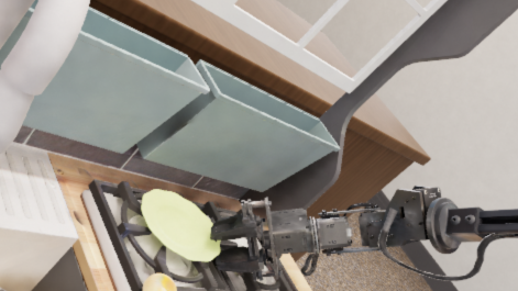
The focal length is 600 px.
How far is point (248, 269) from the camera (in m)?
0.641
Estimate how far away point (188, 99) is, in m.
0.590
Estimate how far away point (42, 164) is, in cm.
61.2
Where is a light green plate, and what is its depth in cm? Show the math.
Pixel: (180, 221)
Edge pixels: (147, 192), (213, 258)
Size in pixels = sqrt((213 - 147)**2 + (258 - 192)**2) = 93 px
Actual size ~ 9.8 cm
Distance from the camera = focal length * actual size / size in pixels = 600 * 9.8 / 93 = 63.2 cm
